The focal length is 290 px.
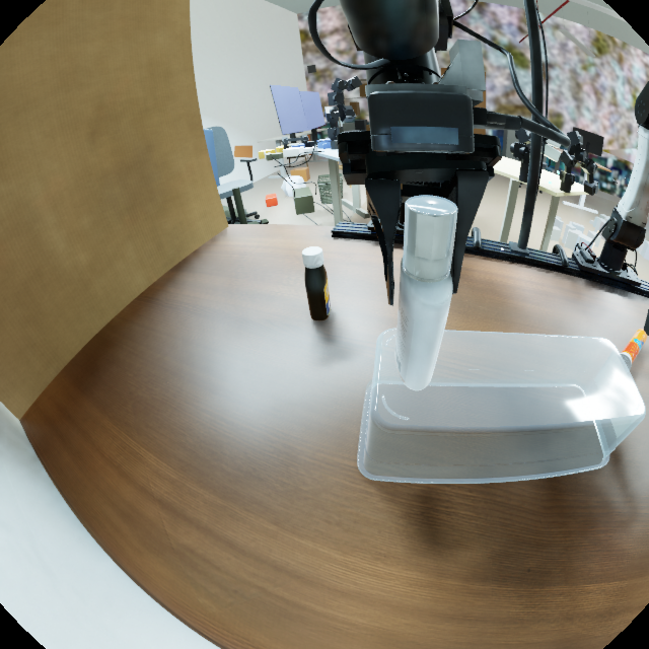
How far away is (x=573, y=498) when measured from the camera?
7.73 inches

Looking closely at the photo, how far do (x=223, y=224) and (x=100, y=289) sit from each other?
1.432 feet

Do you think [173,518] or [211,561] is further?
[173,518]

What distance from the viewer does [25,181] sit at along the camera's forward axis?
286 millimetres

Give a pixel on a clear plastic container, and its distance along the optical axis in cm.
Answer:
(572, 381), 20.4 cm

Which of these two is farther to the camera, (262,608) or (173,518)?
(173,518)

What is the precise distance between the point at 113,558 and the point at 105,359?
0.363m

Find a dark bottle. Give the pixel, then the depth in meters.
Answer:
(320,288), 0.419 meters

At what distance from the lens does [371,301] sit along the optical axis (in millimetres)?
486

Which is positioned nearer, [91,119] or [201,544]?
[201,544]

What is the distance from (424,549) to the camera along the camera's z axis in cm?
20.4

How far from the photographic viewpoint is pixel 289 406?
0.347 metres

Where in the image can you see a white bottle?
(427, 318)

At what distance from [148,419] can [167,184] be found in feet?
1.886

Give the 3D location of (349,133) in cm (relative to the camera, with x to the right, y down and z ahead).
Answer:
(1.5, -11.2, 14.7)

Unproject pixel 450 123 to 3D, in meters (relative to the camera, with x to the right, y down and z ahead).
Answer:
(0.046, -0.074, 0.084)

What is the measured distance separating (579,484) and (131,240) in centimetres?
89.0

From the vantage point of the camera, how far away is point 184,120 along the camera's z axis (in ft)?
1.909

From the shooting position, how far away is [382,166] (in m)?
0.147

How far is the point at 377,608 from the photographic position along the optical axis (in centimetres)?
16.6
